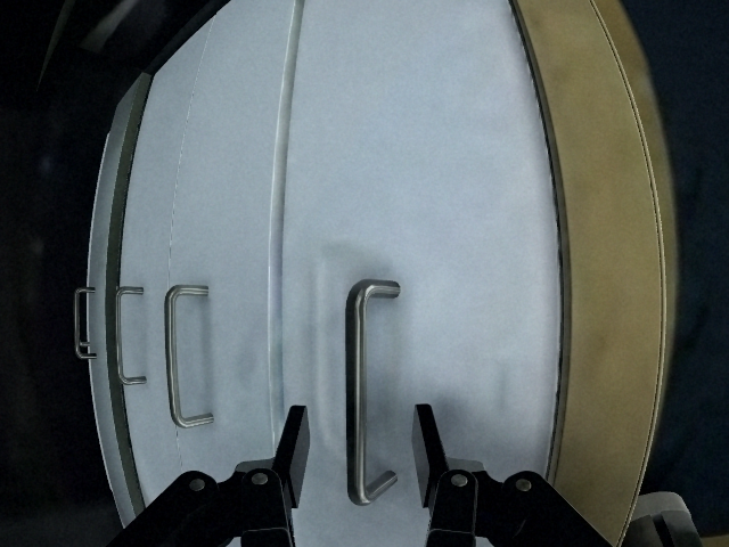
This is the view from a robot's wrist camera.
Prompt: Calculate the distance from the white drawer at (160, 168) to point (703, 116).
(A) 223 millimeters
(B) 477 millimeters
(C) 2183 millimeters
(D) 1021 millimeters
Response: B

Prompt: How far away from the viewer does the white drawer at (160, 168) sit?
(A) 146 millimeters
(B) 321 millimeters
Response: B

Prompt: Between point (373, 524) and point (58, 94), how much farther out is the latter?
(A) 341 millimeters
(B) 167 millimeters
(C) 82 millimeters
Response: A

